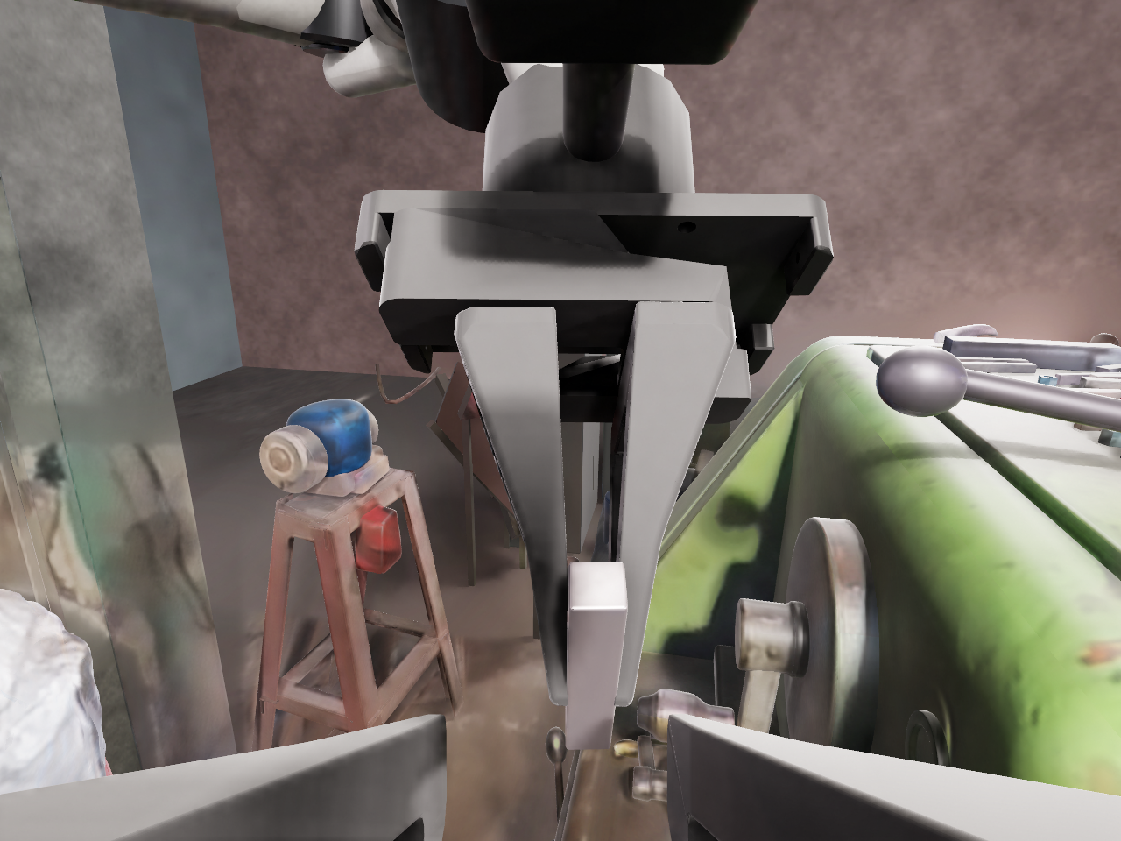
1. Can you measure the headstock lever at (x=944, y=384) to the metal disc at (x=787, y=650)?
roughly 21.8 centimeters
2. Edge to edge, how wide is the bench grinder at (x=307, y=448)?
roughly 22.7 centimeters
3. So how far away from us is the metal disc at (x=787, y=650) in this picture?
roughly 43.8 centimeters
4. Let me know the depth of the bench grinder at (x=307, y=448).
roughly 124.2 centimeters
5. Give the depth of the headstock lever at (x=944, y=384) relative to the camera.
roughly 30.2 centimeters
